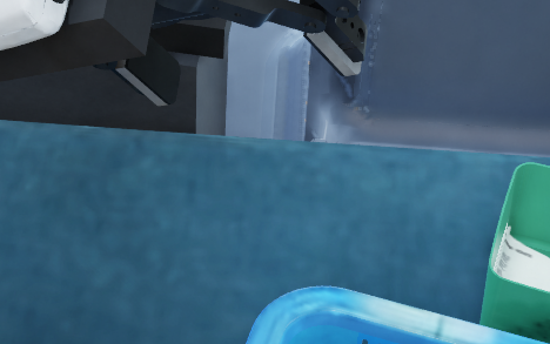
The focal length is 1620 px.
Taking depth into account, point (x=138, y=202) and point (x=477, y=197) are 20 cm apart.
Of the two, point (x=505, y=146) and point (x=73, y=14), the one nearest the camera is point (x=73, y=14).
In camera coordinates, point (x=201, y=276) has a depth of 90 cm.
